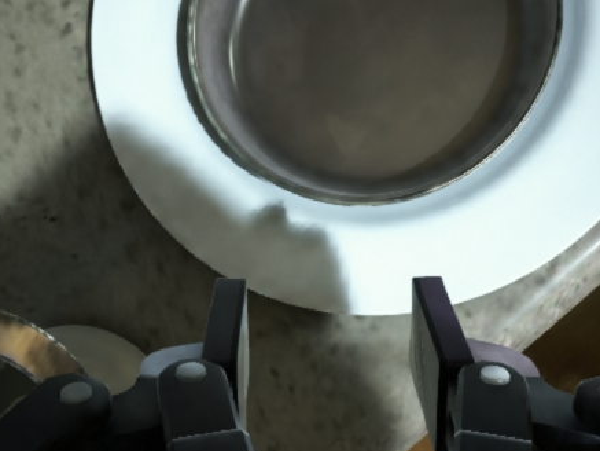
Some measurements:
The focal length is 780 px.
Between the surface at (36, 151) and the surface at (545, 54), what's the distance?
about 21.1 centimetres
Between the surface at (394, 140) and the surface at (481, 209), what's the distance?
about 4.3 centimetres
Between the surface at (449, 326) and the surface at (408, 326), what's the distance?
about 14.1 centimetres
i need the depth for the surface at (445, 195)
about 28.6 centimetres
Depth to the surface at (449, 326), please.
about 15.5 centimetres
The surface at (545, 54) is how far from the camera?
about 26.1 centimetres
